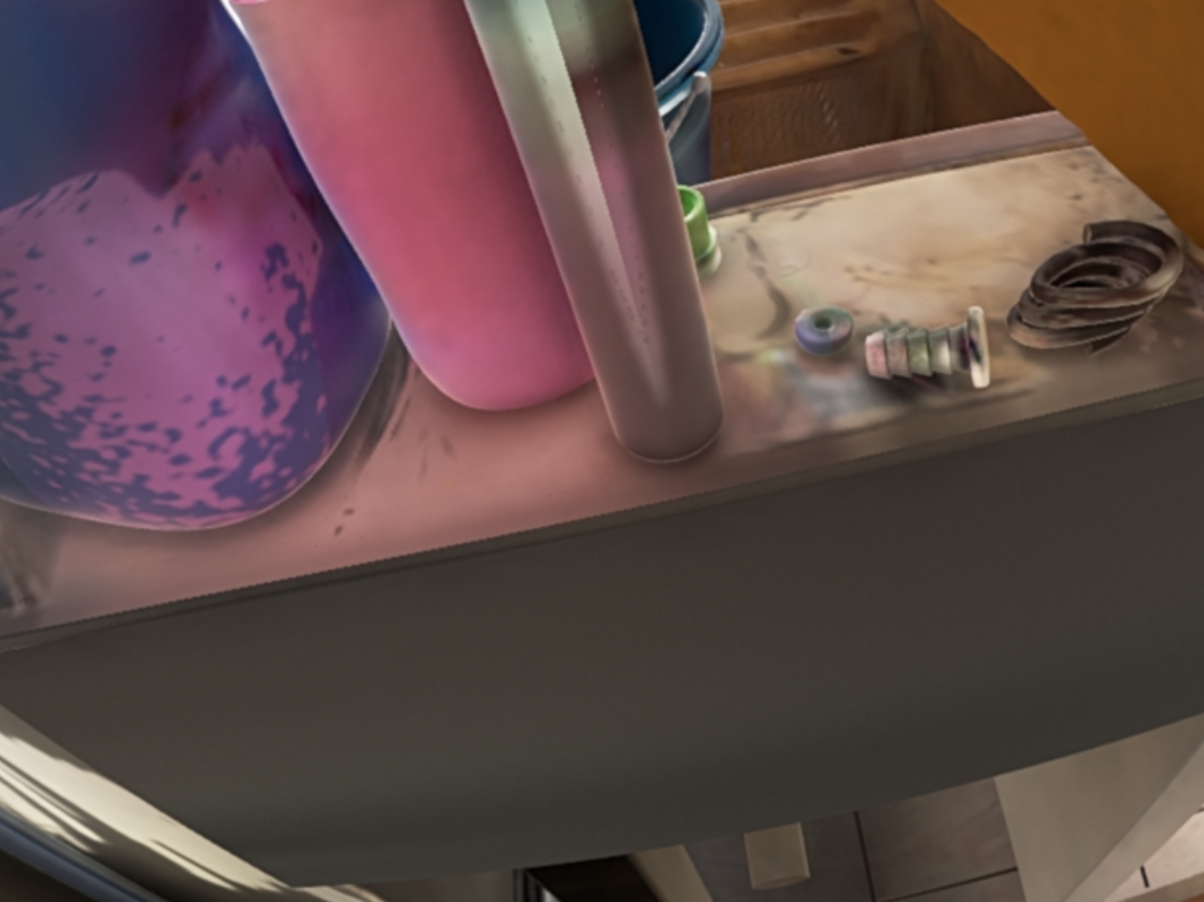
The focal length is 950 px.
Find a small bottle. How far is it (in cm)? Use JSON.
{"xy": [657, 398], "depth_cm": 24.1}
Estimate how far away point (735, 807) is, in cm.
43.9
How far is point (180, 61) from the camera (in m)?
0.225
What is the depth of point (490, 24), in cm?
16.9
